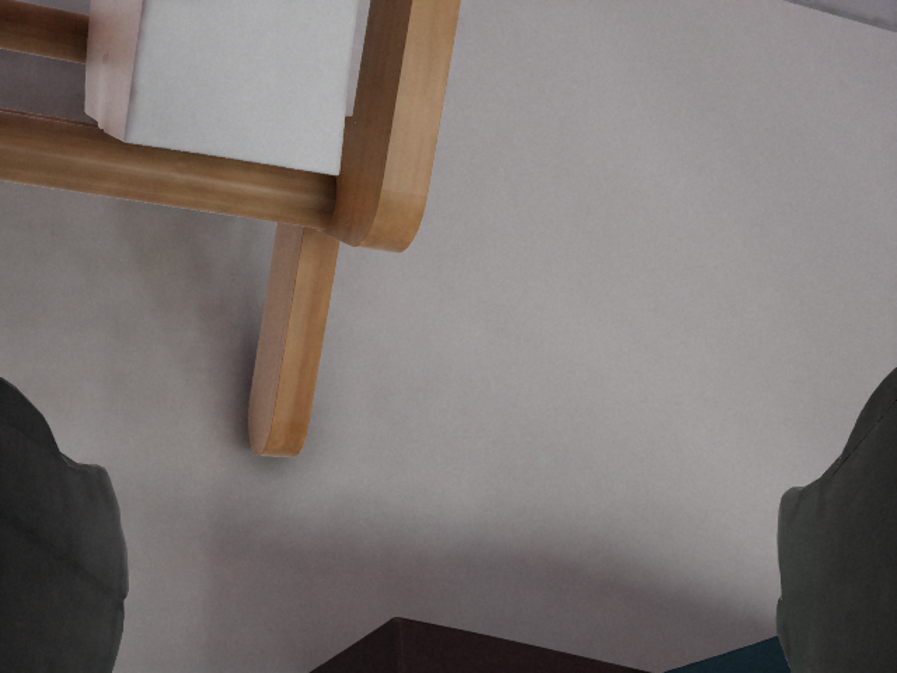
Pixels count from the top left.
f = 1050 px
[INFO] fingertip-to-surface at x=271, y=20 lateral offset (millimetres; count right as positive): -31
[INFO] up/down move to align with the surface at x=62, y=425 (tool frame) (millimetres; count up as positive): -61
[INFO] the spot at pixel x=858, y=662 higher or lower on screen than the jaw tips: lower
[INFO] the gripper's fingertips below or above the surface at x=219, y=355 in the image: below
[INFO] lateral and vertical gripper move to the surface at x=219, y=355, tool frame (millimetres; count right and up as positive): (-70, -51)
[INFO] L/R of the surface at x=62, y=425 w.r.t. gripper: left
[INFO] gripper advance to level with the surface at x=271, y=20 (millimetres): 106
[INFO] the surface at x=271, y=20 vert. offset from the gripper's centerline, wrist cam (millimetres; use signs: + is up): +45
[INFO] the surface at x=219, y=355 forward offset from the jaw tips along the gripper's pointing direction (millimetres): 223
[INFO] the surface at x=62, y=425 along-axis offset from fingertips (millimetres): 187
